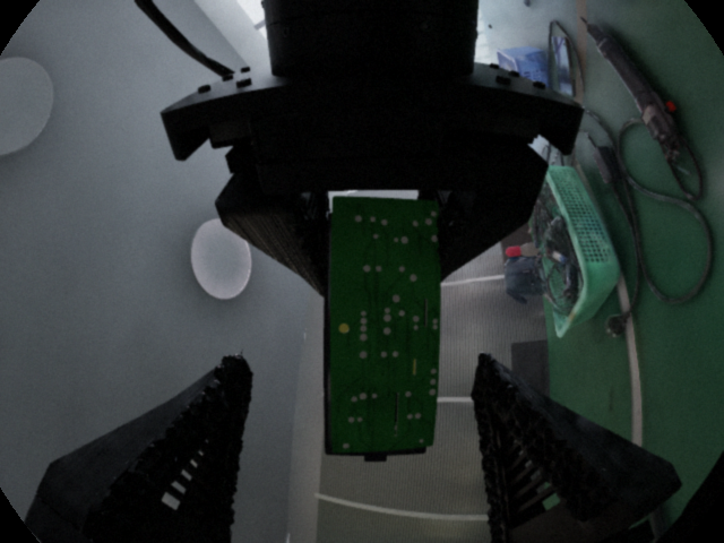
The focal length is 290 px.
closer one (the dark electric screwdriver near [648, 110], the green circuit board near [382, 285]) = green circuit board
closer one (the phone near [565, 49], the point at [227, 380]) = point at [227, 380]
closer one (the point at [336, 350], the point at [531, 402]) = point at [531, 402]
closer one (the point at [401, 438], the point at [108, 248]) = point at [401, 438]
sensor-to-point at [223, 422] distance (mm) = 81
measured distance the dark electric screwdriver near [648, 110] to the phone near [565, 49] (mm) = 342
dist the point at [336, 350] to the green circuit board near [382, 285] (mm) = 25
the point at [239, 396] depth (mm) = 89
